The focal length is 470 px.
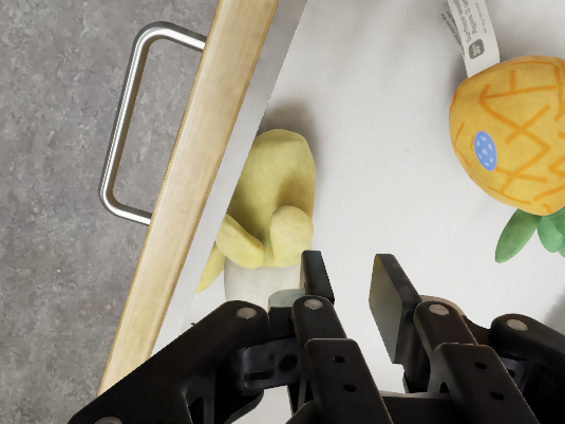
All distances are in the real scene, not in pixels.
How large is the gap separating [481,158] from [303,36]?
0.394 ft

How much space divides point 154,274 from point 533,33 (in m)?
0.26

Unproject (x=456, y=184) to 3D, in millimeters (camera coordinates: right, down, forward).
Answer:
(118, -18, 333)

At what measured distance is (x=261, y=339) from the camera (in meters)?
0.12

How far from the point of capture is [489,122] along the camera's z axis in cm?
24.8

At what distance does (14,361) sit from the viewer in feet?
4.17

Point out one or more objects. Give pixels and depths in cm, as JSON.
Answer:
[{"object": "toy pineapple", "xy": [545, 126], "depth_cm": 23.7}]

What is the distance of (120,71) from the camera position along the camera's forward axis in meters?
0.95

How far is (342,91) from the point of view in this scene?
296mm

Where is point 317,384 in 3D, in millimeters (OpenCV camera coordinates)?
(6, 34, 93)

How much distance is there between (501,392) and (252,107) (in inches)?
5.64

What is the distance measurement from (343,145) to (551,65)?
0.12 metres

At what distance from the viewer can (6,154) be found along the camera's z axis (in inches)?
39.63

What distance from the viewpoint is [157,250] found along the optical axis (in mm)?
193

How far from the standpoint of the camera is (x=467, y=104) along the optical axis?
258 mm
